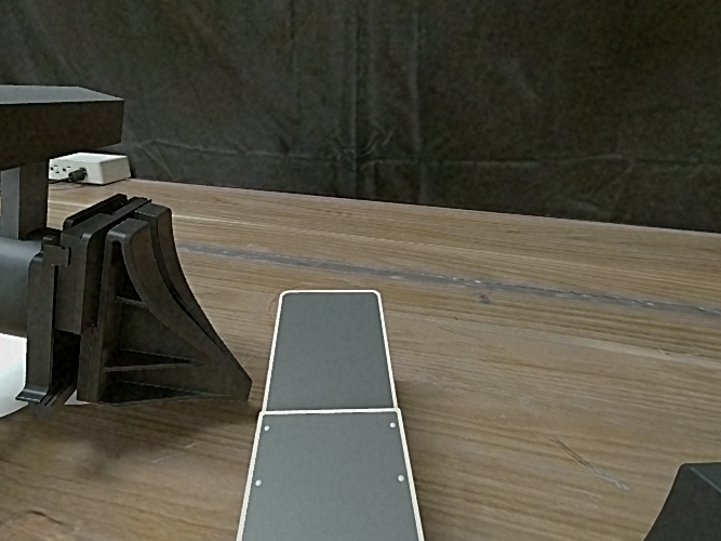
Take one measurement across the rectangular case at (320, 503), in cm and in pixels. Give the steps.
Actual size ≈ 6.2 cm
Endpoints: (240, 518), (414, 487)
Apparent size = √((414 − 240)² + (518 − 487)²) = 177 px
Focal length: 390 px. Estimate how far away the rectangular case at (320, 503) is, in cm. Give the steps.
Depth = focal length × actual size ÷ apparent size = 390 × 6.2 ÷ 177 = 13.7 cm
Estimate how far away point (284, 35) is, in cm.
63.7
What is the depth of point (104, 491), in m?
0.20
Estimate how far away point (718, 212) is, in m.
0.59
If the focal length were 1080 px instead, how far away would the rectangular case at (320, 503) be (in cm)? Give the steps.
Depth = focal length × actual size ÷ apparent size = 1080 × 6.2 ÷ 177 = 37.8 cm
